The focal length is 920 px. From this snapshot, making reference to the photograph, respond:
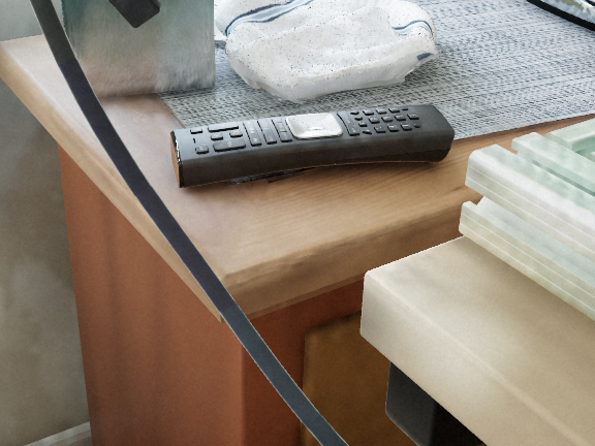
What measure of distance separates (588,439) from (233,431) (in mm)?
405

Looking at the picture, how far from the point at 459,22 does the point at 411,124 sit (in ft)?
0.998

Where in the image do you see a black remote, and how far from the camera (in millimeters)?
(279, 148), 593 millimeters

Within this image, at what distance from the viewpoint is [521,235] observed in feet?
1.141

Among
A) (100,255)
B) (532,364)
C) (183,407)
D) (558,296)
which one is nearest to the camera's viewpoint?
(532,364)

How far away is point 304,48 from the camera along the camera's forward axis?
0.724 meters

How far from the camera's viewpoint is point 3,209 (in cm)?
98.0

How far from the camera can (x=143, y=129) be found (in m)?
0.664

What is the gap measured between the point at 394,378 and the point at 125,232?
410 millimetres

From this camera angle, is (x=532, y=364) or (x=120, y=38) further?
(x=120, y=38)

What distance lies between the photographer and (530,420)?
293 mm

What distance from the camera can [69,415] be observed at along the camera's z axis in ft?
3.829

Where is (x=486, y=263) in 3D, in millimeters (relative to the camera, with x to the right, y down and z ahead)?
(74, 16, 358)

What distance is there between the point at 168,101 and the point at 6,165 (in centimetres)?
32.6

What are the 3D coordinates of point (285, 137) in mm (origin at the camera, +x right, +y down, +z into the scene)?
(-8, -56, 598)

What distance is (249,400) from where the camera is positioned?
62.5 centimetres

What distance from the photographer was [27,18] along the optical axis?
896mm

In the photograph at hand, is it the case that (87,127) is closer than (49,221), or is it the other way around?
(87,127)
